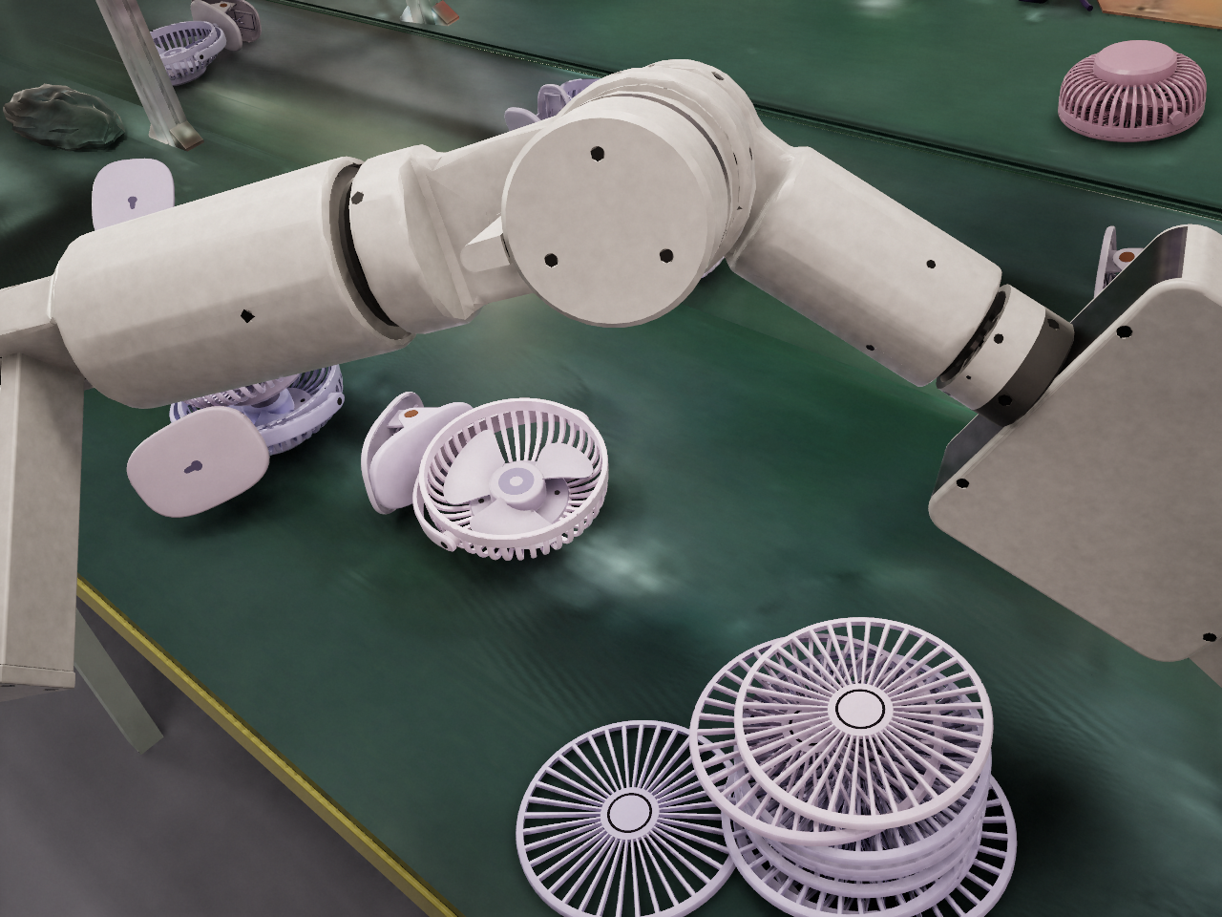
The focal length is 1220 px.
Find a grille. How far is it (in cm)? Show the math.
Location: (619, 824)
Edge pixels: (521, 866), (689, 804)
Size in pixels = sqrt((689 - 521)**2 + (866 - 804)**2) = 179 px
Physical size ~ 10.3 cm
Depth = focal length * physical size / size in pixels = 1220 * 10.3 / 179 = 70.2 cm
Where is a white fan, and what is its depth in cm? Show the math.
Location: (207, 478)
Edge pixels: (127, 472), (324, 425)
Size in pixels = sqrt((324 - 127)**2 + (472 - 425)**2) = 203 px
Physical size ~ 16.0 cm
Depth = focal length * physical size / size in pixels = 1220 * 16.0 / 203 = 96.2 cm
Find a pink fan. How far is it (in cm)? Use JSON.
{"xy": [1109, 69], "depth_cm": 120.7}
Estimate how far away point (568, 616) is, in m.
0.85
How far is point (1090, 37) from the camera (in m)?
1.40
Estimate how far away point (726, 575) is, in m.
0.86
